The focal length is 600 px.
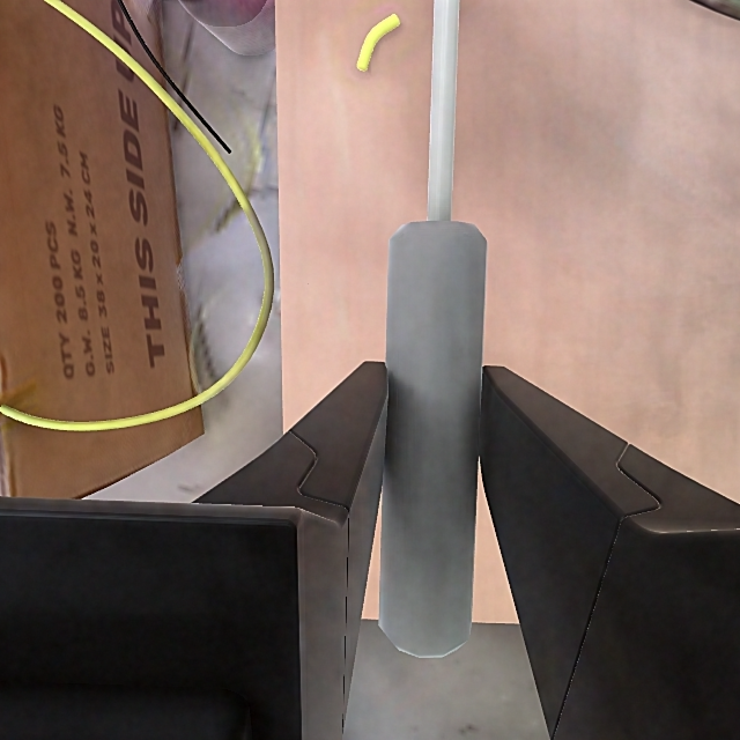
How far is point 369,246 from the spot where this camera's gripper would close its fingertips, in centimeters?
11.0

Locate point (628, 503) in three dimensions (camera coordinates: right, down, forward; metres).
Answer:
(0.026, 0.014, 0.060)

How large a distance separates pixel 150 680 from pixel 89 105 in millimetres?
423

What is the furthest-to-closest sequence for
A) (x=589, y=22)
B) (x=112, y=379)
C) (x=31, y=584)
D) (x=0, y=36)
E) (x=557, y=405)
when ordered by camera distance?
(x=112, y=379) → (x=0, y=36) → (x=589, y=22) → (x=557, y=405) → (x=31, y=584)

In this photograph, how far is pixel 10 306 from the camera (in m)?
0.290

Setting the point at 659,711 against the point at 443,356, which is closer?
the point at 659,711

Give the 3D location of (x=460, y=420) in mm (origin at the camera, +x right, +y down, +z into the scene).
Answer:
(15, 8, 97)

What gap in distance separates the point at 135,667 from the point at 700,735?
0.142ft

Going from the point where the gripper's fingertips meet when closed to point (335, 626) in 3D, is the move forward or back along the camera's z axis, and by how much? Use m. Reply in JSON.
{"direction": "back", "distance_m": 0.053}

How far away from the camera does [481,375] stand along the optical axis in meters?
0.102

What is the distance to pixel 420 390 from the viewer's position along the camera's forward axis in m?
0.096

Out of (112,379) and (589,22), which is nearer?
(589,22)

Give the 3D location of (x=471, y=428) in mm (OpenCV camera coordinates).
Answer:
(17, 10, 99)

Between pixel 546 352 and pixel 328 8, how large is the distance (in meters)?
0.139

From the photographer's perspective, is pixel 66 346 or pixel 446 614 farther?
pixel 66 346

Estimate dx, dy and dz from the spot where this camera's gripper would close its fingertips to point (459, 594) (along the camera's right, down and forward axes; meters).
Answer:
(0.006, 0.034, -0.009)

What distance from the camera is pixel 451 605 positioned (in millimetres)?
100

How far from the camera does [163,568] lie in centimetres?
3.5

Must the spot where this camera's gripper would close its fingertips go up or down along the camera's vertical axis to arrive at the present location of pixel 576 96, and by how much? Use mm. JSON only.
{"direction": "up", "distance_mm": 95}

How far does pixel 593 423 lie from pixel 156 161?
478mm

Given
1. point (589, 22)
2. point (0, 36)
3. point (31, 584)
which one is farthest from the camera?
point (0, 36)

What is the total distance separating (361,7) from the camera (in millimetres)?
204

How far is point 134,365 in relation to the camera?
0.408 metres

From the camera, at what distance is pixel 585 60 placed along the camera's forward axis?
0.199 m

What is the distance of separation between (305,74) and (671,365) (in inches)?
6.31

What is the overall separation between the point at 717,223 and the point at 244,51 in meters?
0.423

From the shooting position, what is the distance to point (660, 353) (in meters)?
0.203
